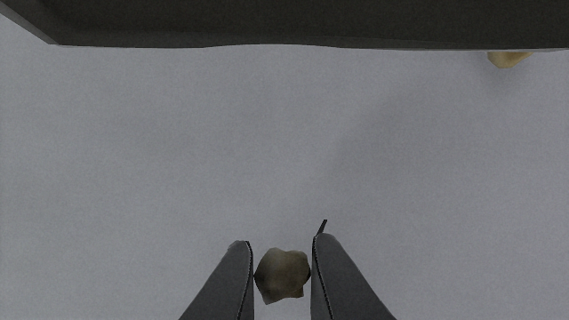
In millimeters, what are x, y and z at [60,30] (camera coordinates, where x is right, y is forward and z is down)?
(-7, 18, -4)

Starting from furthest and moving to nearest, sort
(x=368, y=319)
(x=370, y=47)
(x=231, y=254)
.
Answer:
1. (x=231, y=254)
2. (x=368, y=319)
3. (x=370, y=47)

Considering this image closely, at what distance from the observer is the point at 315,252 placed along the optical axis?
97 millimetres

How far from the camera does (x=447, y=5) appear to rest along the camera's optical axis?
0.70 inches

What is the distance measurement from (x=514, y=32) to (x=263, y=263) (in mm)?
93

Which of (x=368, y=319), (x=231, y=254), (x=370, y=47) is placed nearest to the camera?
(x=370, y=47)

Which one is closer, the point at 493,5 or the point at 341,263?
the point at 493,5

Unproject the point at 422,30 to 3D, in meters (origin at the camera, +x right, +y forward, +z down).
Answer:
(0.005, 0.018, -0.004)

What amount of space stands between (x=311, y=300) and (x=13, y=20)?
0.312 ft

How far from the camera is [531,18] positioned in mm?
18

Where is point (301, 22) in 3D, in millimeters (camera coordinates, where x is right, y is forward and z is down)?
(1, 18, -5)

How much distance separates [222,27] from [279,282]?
0.092 meters

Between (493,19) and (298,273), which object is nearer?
(493,19)

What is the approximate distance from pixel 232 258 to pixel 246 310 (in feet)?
0.044

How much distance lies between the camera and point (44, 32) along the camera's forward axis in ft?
0.057

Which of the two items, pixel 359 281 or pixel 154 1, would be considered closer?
pixel 154 1

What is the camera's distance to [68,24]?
0.018 m

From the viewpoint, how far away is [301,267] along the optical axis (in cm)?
10.5

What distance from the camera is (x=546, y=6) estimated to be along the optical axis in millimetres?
18

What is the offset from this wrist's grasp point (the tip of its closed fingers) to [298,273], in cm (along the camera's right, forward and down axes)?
(0.3, -0.5, 0.2)

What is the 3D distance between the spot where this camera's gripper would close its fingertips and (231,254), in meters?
0.015

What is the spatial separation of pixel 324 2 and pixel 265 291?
9.6 cm

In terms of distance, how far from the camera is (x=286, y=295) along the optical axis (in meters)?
0.107

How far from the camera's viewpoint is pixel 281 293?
10.7 centimetres
